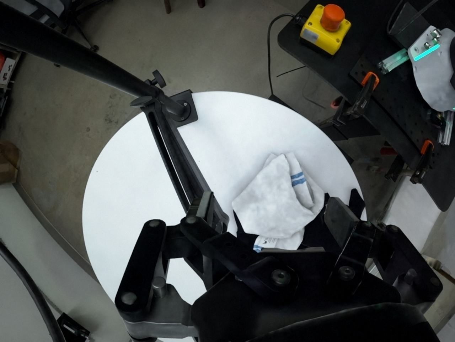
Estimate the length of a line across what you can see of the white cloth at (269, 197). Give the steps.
Physical size ≈ 16.3 cm
Edges: (250, 182), (304, 226)
Size in the image = sqrt((304 - 250)^2 + (226 - 182)^2) = 70 px
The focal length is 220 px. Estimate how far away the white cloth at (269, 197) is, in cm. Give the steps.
Distance from the camera = focal length * physical size / size in the image = 220 * 16.3 / 70 = 51.2 cm
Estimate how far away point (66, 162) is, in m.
1.376
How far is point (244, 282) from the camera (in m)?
0.075
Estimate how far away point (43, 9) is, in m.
0.724
